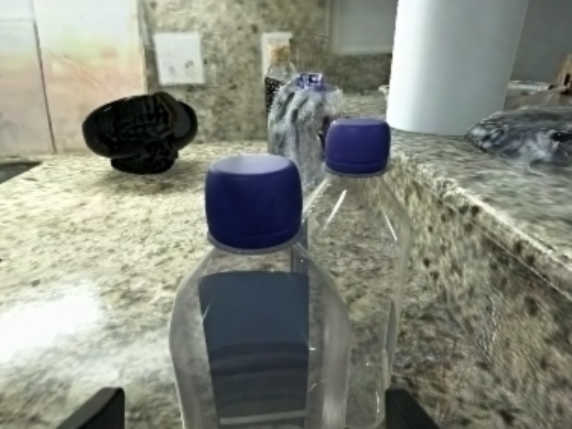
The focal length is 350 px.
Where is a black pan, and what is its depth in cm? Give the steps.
Position in the image: (145, 125)
Edges: (85, 144), (197, 126)
Size in the image = sqrt((197 - 85)^2 + (144 - 126)^2) = 113 px
True size: about 20.8 cm
Depth = focal length * true size / size in the image = 350 * 20.8 / 113 = 64.4 cm
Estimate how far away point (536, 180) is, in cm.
28.6
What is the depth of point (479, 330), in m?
0.28
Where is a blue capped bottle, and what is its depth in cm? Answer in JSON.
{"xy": [242, 365], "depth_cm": 10.1}
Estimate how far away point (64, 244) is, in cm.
45.5
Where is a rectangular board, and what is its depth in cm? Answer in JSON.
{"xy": [20, 61], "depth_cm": 84.7}
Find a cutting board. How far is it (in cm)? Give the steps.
Position in the image: (90, 66)
Edges: (42, 64), (144, 53)
Size in the image = sqrt((144 - 42)^2 + (64 - 53)^2) = 103 px
True size: about 23.9 cm
Depth = focal length * true size / size in the image = 350 * 23.9 / 103 = 81.2 cm
